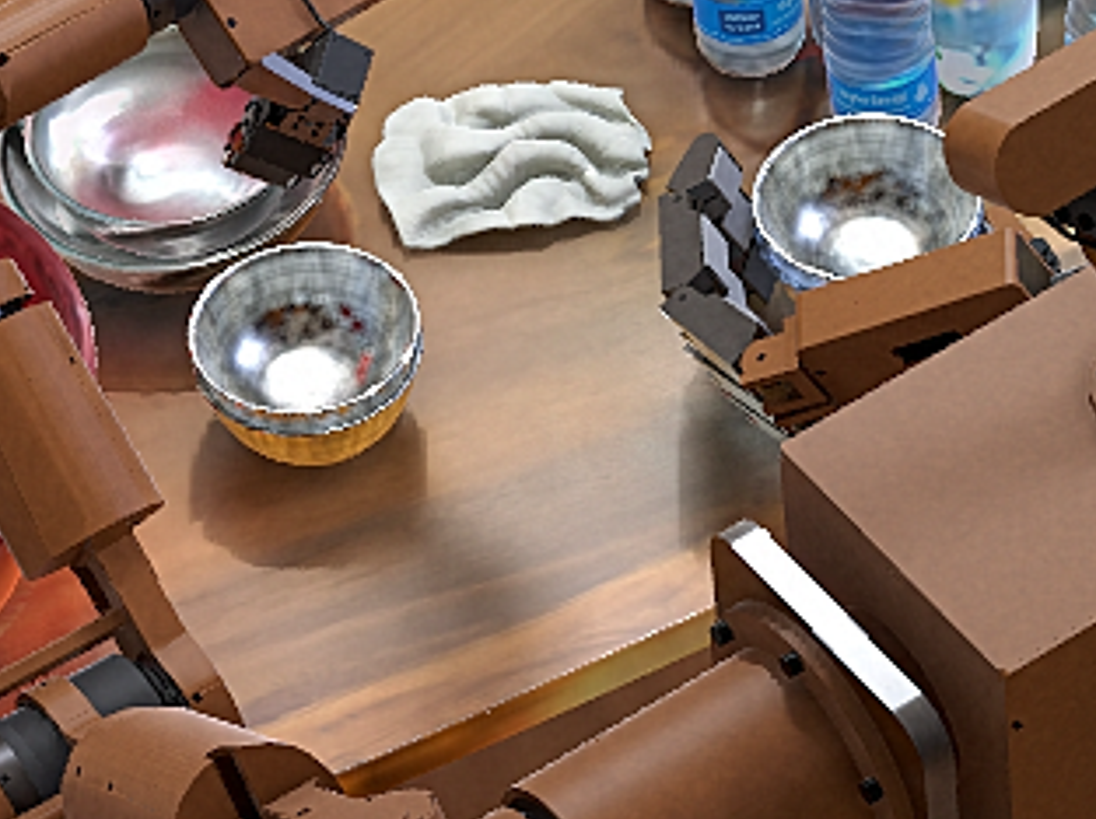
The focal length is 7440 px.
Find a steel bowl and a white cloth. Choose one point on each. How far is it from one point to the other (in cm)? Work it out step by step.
Steel bowl: at (271, 320), depth: about 384.7 cm
White cloth: at (495, 173), depth: about 392.9 cm
Difference in the image plane: about 13.8 cm
Depth difference = 392.9 - 384.7 = 8.2 cm
Total distance = sqrt(difference in the image plane^2 + depth difference^2) = sqrt(13.8^2 + 8.2^2) = 16.1 cm
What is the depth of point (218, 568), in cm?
379.1
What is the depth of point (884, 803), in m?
3.10
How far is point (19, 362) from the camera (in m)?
3.35
